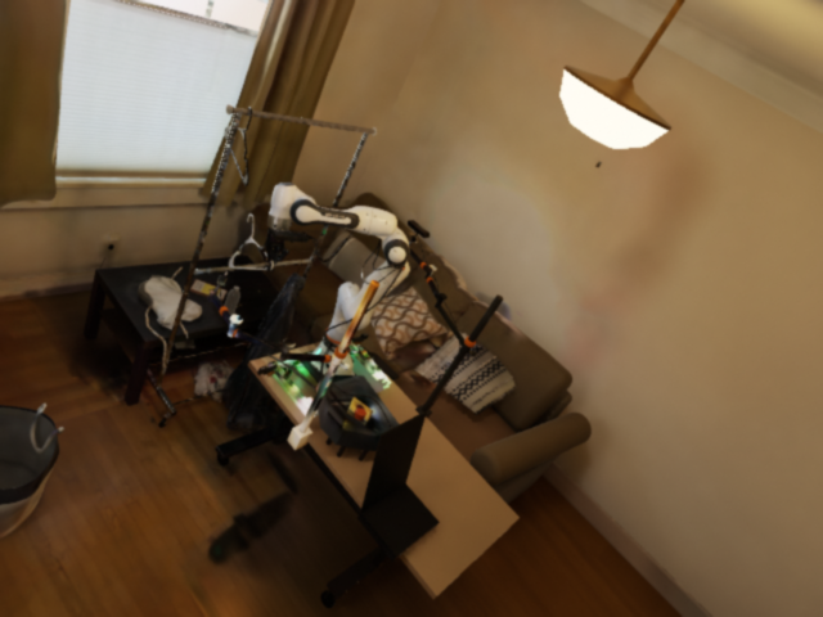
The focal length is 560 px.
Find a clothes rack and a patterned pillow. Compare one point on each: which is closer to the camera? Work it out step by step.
Clothes rack: at (153, 383), depth ≈ 287.0 cm
Patterned pillow: at (410, 324), depth ≈ 339.9 cm
Compare the depths: 287.0 < 339.9
Closer to the camera: clothes rack
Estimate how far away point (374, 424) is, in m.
2.24
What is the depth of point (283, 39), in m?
2.87
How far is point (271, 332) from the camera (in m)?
2.83
